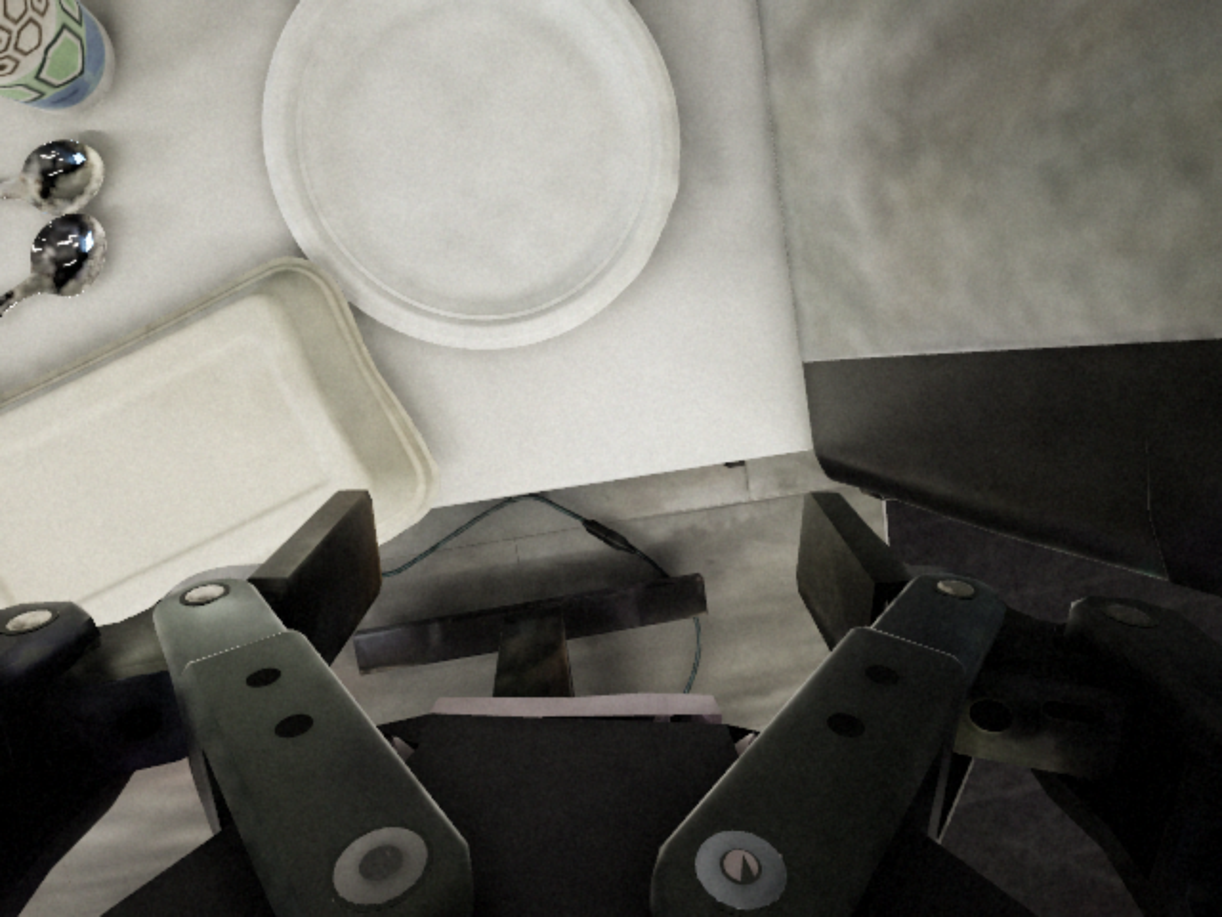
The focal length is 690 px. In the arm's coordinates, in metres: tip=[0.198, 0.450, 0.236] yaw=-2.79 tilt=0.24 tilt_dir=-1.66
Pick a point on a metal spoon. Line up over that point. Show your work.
Metal spoon: at (42, 182)
Where the gripper would land: (557, 425)
Error right in the image ~ -0.280 m
Error up in the image ~ 0.136 m
Image right, in the arm's axes = (cos(yaw), sin(yaw)) = (cos(-2.79), sin(-2.79)) = (-0.939, -0.344)
Image up, in the arm's axes = (-sin(yaw), cos(yaw)) = (0.344, -0.939)
Move = error right * image right + error up * image up = -0.280 * (-0.939, -0.344) + 0.136 * (0.344, -0.939) = (0.310, -0.031) m
New position = tip + move = (0.198, 0.450) + (0.310, -0.031) = (0.508, 0.419) m
Length of the move = sqrt(0.310**2 + (-0.031)**2) = 0.312 m
Lined up to begin with (within 0.02 m)? 0.312 >= 0.02, so no
